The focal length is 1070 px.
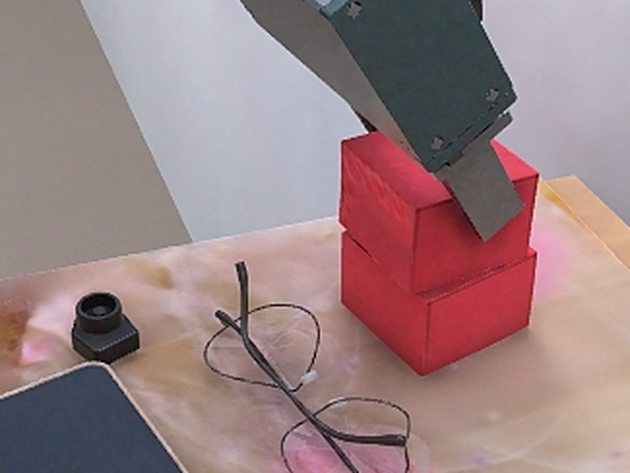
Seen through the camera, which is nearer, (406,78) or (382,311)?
(406,78)

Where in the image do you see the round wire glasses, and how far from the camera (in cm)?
(332, 460), 45.1 cm

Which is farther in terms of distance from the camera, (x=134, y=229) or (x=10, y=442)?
(x=134, y=229)

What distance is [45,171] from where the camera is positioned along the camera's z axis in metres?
2.064

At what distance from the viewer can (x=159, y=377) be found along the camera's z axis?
0.498m

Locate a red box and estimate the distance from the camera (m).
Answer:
[506, 287], 0.502 m

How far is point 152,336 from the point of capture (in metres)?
0.521

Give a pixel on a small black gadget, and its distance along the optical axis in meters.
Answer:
(95, 320), 0.503 meters

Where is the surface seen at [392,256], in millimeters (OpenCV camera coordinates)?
(35, 9, 481)

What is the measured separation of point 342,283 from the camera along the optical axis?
53.6 cm

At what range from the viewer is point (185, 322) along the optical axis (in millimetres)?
530

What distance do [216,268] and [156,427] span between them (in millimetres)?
116

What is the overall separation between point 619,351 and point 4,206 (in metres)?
1.614

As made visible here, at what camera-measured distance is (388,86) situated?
14.01 inches

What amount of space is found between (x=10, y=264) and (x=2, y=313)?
1335 millimetres

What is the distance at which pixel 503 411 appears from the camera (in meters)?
0.483

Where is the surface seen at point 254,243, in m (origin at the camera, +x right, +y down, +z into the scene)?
(-0.033, 0.004, 0.587)

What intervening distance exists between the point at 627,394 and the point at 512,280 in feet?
0.240

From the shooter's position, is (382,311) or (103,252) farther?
(103,252)

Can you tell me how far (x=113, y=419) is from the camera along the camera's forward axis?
18.29 inches
